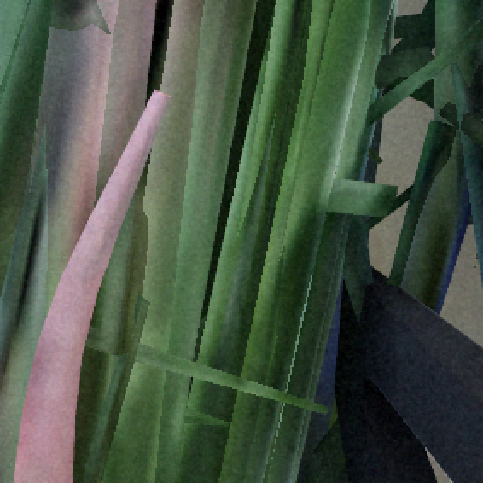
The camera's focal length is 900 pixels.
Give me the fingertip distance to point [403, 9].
about 58 mm

